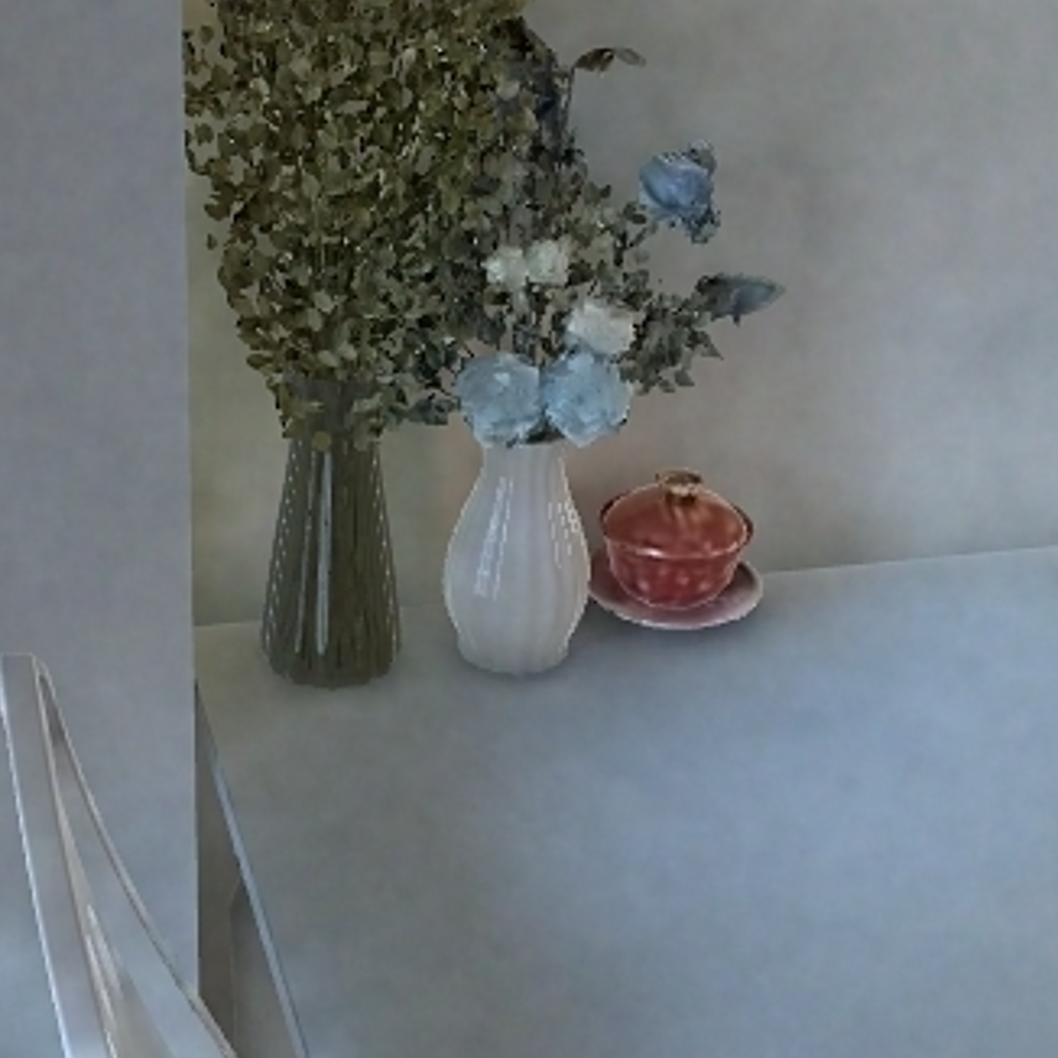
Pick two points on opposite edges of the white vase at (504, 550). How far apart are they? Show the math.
Physical size ≈ 9.0 cm
Opposite edges: (448, 550), (586, 550)
Size in the image = 586 − 448 = 138 px
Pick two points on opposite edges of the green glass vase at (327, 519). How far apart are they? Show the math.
Physical size ≈ 7.1 cm
Opposite edges: (275, 519), (389, 519)
Size in the image = 389 − 275 = 114 px
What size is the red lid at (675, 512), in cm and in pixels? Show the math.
Physical size ≈ 9.2 cm
Opposite edges: (606, 512), (739, 512)
Size in the image = 739 − 606 = 133 px
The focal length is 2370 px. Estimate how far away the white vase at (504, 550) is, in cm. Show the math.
Distance = focal length × physical size / size in the image = 2370 × 9.0 / 138 = 154.6 cm
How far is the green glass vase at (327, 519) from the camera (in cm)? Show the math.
Distance = focal length × physical size / size in the image = 2370 × 7.1 / 114 = 147.6 cm
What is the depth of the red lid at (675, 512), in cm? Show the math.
Distance = focal length × physical size / size in the image = 2370 × 9.2 / 133 = 163.9 cm
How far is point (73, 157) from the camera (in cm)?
122.8
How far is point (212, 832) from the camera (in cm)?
173.1
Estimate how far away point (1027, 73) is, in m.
1.679
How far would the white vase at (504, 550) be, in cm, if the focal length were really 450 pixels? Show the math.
Distance = focal length × physical size / size in the image = 450 × 9.0 / 138 = 29.3 cm
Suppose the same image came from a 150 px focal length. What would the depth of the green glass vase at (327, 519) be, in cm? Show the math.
Distance = focal length × physical size / size in the image = 150 × 7.1 / 114 = 9.3 cm
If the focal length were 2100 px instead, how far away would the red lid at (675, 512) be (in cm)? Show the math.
Distance = focal length × physical size / size in the image = 2100 × 9.2 / 133 = 145.3 cm
